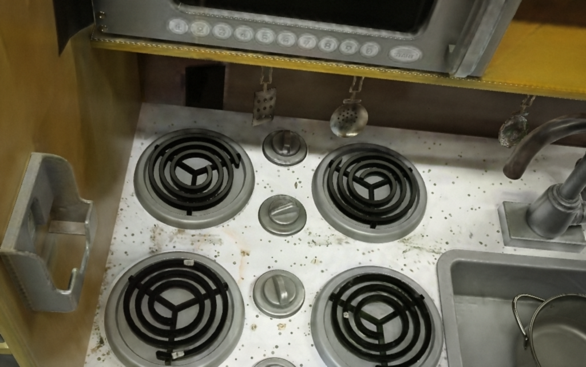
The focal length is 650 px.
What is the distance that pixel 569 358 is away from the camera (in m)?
0.741

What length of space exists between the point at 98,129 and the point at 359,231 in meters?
0.300

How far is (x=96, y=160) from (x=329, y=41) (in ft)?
0.757

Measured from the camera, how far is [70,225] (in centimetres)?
44.5

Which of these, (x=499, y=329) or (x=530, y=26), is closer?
(x=530, y=26)

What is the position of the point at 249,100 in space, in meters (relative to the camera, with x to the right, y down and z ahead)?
(-0.053, -0.100, 0.788)

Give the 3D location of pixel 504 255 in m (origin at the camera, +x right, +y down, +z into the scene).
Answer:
(0.237, 0.081, 0.729)

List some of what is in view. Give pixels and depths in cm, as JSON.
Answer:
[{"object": "tap spout", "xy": [539, 140], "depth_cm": 60.1}, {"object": "hob knob", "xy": [273, 288], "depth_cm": 66.0}, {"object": "hanging spatula", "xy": [261, 120], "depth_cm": 71.3}, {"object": "hanging strainer utensil", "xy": [355, 129], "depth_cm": 73.0}]

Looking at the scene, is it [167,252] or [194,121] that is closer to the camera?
[167,252]

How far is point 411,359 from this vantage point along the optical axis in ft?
2.059

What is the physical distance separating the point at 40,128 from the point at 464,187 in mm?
526

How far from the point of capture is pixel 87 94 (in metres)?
0.517

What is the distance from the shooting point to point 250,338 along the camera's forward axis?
637 millimetres

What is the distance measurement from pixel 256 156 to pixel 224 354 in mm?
248

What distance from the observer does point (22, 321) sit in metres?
0.404

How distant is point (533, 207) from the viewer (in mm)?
729

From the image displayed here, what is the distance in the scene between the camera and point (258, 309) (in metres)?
0.656

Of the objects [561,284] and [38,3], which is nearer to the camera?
[38,3]
